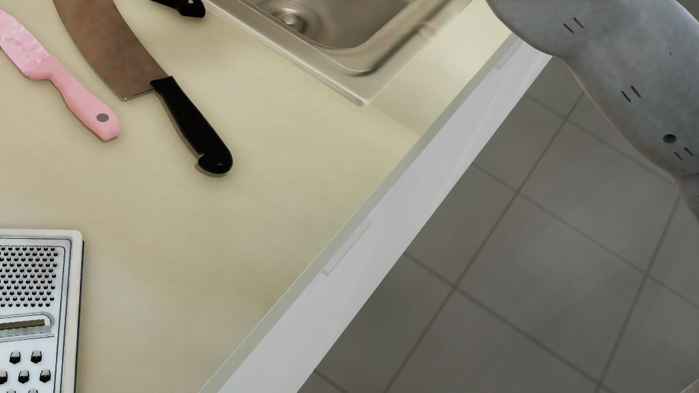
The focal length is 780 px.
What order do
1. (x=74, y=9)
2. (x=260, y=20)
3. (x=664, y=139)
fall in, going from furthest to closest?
(x=260, y=20) → (x=74, y=9) → (x=664, y=139)

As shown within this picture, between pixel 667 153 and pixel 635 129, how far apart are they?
34mm

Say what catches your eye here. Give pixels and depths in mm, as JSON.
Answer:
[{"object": "pink knife", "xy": [37, 69], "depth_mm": 752}, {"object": "cleaver", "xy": [116, 57], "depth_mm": 798}]

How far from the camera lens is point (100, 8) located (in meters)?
0.841

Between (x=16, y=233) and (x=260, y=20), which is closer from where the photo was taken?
(x=16, y=233)

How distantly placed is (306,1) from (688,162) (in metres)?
0.759

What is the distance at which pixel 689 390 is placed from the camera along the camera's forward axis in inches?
22.82

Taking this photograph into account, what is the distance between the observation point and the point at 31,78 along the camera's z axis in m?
0.754

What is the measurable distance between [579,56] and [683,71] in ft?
0.260

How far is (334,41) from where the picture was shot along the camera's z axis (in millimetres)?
1210

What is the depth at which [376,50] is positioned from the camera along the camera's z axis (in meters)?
0.928

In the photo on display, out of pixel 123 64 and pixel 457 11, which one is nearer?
pixel 123 64

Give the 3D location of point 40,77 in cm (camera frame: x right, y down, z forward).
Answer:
(-30.0, -11.6, 75.6)

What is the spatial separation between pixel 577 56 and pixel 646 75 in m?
0.054

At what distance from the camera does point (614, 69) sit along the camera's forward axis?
0.606 meters

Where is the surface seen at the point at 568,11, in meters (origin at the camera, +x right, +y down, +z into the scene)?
(0.164, -0.138, 0.582)

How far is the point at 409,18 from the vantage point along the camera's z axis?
98.5 centimetres

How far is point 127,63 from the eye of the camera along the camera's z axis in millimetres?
795
